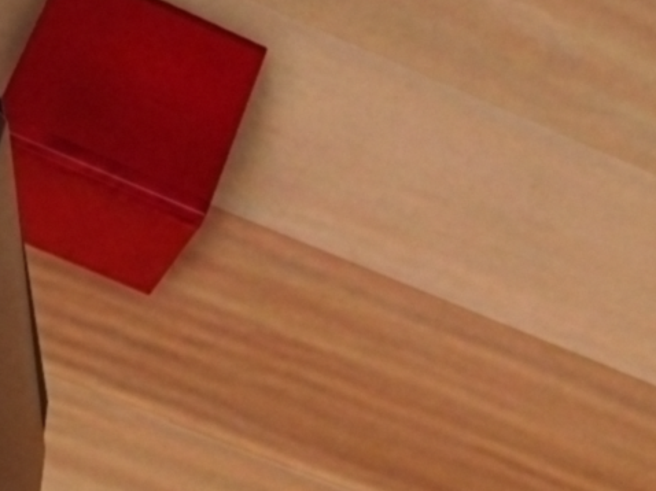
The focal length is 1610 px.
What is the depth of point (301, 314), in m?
0.23
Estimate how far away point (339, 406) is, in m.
0.23
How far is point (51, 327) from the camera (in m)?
0.23
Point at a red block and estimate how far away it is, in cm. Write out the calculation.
Position in the image: (106, 199)
Edges: (57, 257), (172, 4)
Apparent span = √((172 − 57)² + (257 − 4)²) = 278 px
Physical span ≈ 3.8 cm
Distance from the camera = focal length × physical span ÷ apparent span = 1610 × 3.8 ÷ 278 = 22.0 cm
